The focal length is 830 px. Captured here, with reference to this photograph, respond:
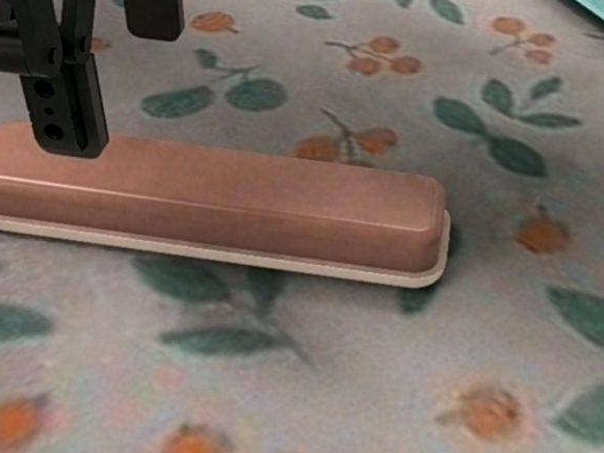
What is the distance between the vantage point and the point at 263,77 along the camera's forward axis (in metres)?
0.439

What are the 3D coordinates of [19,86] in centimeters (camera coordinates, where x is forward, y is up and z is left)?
(43.0, 7.0, 14.0)

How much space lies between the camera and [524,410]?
0.932 feet

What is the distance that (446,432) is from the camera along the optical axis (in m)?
0.278

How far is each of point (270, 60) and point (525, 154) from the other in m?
0.149

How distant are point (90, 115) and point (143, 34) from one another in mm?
83

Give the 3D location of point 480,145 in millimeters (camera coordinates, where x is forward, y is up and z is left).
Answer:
(396, 39, -87)

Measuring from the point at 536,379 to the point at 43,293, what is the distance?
185 millimetres

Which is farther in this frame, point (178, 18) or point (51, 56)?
point (178, 18)

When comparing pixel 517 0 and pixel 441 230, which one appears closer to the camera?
pixel 441 230

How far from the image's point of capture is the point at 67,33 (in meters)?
0.247

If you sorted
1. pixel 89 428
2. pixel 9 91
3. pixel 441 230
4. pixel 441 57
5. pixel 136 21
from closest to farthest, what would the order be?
pixel 89 428
pixel 441 230
pixel 136 21
pixel 9 91
pixel 441 57

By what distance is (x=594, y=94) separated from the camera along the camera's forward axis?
1.415 feet

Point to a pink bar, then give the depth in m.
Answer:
[269,191], 0.331 m

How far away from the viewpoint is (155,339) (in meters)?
0.310

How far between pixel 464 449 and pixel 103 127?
0.159 m

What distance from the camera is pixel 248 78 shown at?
439mm

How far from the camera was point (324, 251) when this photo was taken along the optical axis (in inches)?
12.77
